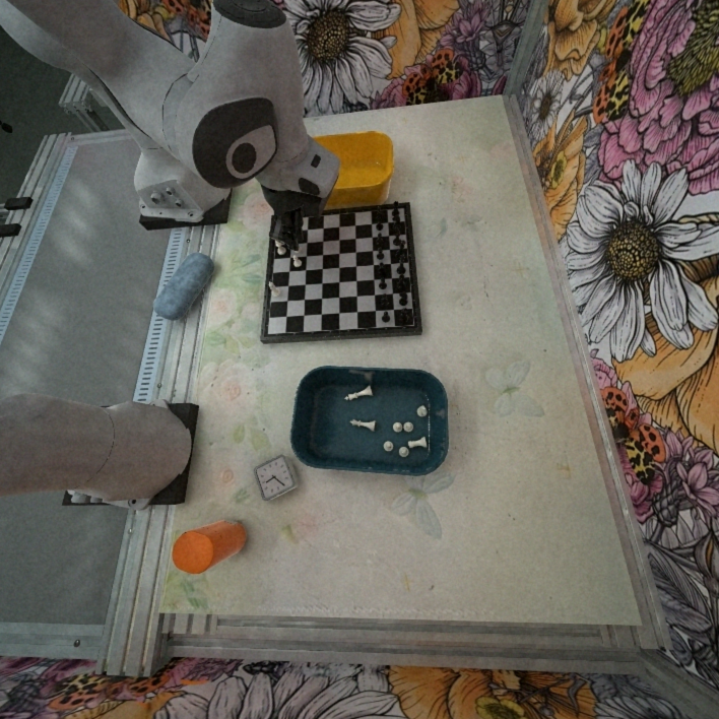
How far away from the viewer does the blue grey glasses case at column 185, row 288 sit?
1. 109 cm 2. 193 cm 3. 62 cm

3

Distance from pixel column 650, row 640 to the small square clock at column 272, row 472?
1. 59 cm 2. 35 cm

1

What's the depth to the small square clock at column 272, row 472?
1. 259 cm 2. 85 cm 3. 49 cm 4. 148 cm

3

